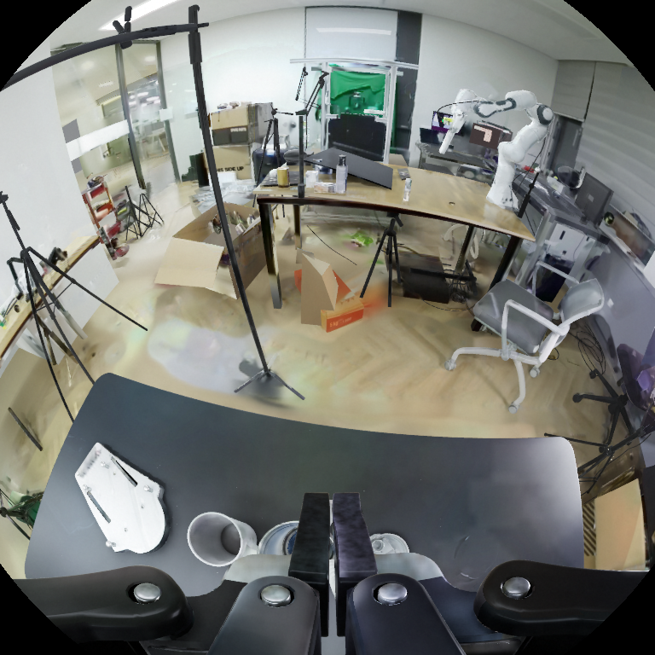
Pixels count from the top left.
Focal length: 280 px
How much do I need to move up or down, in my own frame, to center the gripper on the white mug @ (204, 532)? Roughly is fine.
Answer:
Moving 23 cm down aligns it.
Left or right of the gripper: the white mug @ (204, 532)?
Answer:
Should be left.
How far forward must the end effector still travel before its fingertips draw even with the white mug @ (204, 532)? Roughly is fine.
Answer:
Roughly 29 cm ahead of the tips.
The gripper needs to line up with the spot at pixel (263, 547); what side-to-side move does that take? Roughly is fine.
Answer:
Something like 7 cm left.
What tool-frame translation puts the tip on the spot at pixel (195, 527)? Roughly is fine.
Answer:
Should be 20 cm left, 21 cm down and 27 cm forward.
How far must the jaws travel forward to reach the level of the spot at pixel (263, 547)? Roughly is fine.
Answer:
The spot at pixel (263, 547): 17 cm.
